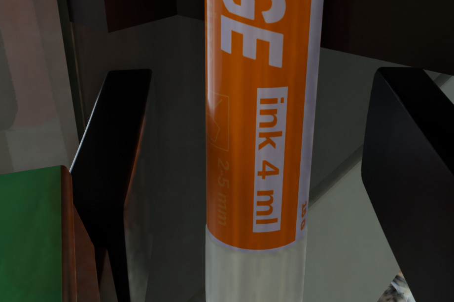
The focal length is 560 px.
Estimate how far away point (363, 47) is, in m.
0.081
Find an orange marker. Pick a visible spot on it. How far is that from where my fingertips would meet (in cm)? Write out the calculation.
Where the fingertips would meet: at (262, 120), depth ≈ 9.2 cm
Orange marker: at (272, 91), depth ≈ 7.3 cm
Ahead = object depth - fingertip depth = 7.3 - 9.2 = -1.9 cm
Right of the fingertips ≈ -0.1 cm
Down from the fingertips ≈ -0.5 cm
Straight-line distance = sqrt(ahead^2 + right^2 + down^2) = sqrt((-1.9)^2 + (-0.1)^2 + (-0.5)^2) = 2.0 cm
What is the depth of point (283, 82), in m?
0.073
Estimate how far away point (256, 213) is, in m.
0.082
